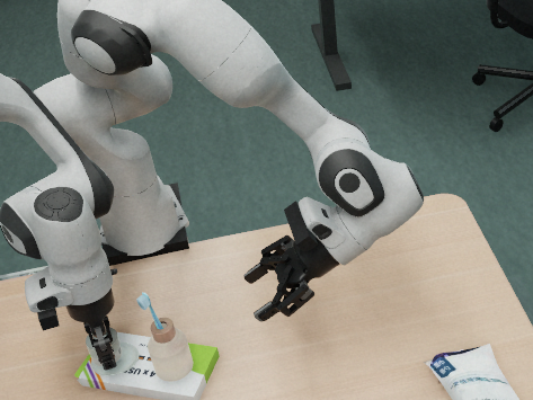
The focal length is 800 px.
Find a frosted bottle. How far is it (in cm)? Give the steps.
Location: (163, 362)
Edges: (152, 362), (189, 350)
Size in pixels = √((189 - 152)² + (362 - 350)²) = 39 px
Physical size ≈ 6.3 cm
Depth = focal length · physical size / size in pixels = 800 · 6.3 / 39 = 129.2 cm
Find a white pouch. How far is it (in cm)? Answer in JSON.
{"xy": [495, 399], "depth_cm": 128.2}
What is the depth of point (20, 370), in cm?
142.1
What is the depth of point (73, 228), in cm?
116.2
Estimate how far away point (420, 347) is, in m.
1.42
